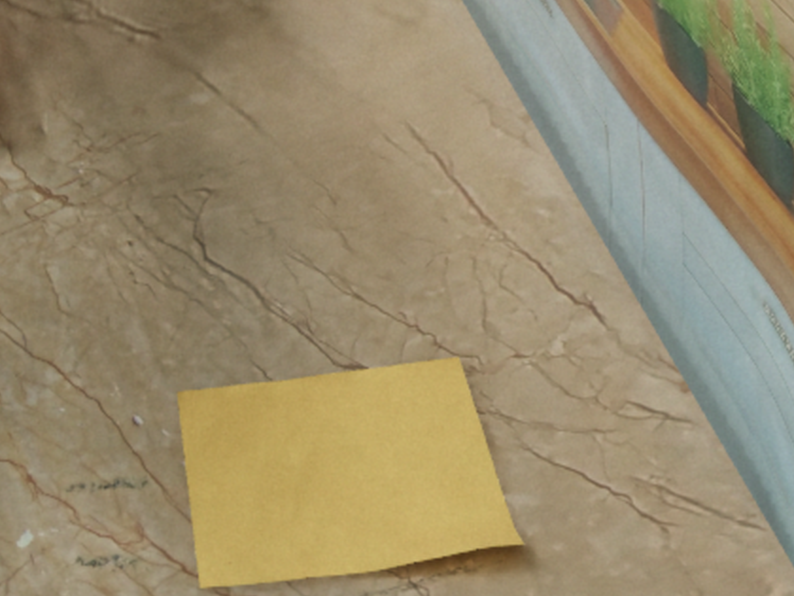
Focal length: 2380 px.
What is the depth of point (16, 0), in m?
1.61
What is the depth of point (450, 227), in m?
1.46
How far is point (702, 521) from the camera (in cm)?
130.6
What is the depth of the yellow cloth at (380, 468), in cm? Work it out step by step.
Actual span ~ 16.9 cm
Edges: (189, 492), (489, 455)
Span in the image = sqrt((489 - 189)**2 + (492 - 455)**2) = 302 px
Depth = focal length * actual span / span in the image = 2380 * 16.9 / 302 = 133.2 cm
